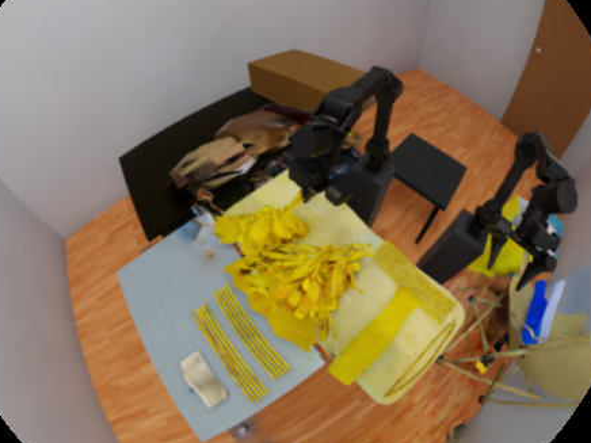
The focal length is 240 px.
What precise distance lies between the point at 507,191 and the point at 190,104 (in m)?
1.65

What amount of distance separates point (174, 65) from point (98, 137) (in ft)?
2.03

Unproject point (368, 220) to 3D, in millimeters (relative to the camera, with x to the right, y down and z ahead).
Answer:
(321, -5, 1042)

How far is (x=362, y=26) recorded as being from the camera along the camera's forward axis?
5.069 ft

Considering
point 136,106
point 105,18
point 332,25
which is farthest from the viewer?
point 332,25

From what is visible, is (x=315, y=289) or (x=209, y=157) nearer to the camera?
(x=315, y=289)

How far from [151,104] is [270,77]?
2.452ft

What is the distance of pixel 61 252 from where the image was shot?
1137 millimetres

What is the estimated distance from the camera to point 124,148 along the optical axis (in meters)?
1.20

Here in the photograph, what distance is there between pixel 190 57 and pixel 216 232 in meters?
1.09

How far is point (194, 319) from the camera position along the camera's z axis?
614 mm

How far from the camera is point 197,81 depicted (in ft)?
3.99

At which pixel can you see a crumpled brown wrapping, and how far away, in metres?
[212, 163], 0.789 metres

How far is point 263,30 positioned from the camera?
1.19 meters

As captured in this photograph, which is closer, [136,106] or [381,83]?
[381,83]

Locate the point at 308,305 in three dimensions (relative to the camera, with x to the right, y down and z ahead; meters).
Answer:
(0.033, 0.208, 0.574)

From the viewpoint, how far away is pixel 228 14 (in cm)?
99.0

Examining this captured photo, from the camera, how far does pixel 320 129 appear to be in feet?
1.36

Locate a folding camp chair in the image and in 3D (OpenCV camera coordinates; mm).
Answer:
[522,308], at (922, 362, 632)
